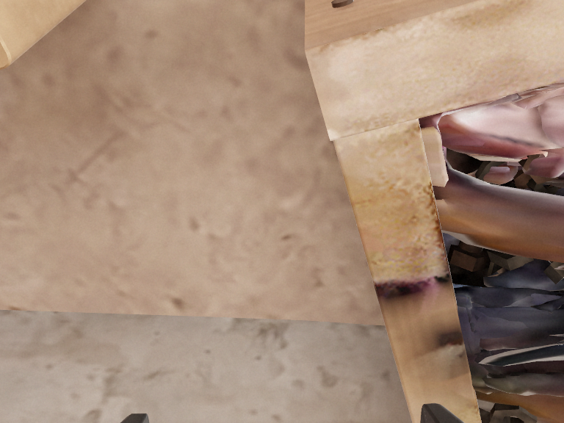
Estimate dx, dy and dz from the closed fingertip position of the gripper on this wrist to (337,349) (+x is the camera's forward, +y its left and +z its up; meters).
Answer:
(0.305, -0.034, -0.049)

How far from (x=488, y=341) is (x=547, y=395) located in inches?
1.09

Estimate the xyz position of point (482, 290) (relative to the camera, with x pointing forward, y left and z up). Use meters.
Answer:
(0.192, -0.058, -0.023)

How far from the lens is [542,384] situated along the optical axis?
0.658 feet

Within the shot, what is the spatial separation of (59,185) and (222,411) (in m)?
0.162

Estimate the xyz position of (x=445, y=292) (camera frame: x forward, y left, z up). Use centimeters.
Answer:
(18.9, -4.7, -2.3)

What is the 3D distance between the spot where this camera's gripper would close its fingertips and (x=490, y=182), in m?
0.101

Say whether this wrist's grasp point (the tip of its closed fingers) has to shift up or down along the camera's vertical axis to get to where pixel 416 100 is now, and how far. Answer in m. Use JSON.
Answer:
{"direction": "up", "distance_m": 0.065}

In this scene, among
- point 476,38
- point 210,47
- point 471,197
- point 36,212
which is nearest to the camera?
point 476,38

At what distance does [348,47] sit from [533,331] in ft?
0.338

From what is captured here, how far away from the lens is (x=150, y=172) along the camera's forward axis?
1.261ft

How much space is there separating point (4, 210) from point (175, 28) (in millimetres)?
158

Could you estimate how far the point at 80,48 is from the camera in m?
0.348

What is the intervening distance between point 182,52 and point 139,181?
83 millimetres

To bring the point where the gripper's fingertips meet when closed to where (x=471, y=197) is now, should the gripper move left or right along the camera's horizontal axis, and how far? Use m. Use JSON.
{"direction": "right", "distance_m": 0.050}

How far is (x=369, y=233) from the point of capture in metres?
0.180

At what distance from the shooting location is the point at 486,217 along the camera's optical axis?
0.176 meters

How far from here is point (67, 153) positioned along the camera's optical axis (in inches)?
14.91

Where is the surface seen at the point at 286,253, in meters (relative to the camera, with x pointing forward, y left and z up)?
(0.411, -0.003, -0.026)

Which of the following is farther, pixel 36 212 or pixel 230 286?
pixel 230 286

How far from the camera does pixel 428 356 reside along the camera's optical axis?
0.202m

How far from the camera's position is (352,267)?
0.414 m

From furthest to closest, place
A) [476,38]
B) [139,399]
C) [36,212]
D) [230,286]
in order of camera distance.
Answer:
[230,286] → [36,212] → [139,399] → [476,38]

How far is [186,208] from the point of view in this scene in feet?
1.300

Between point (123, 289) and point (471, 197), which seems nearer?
point (471, 197)

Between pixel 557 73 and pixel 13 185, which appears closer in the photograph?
pixel 557 73

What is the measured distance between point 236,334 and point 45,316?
12.7 centimetres
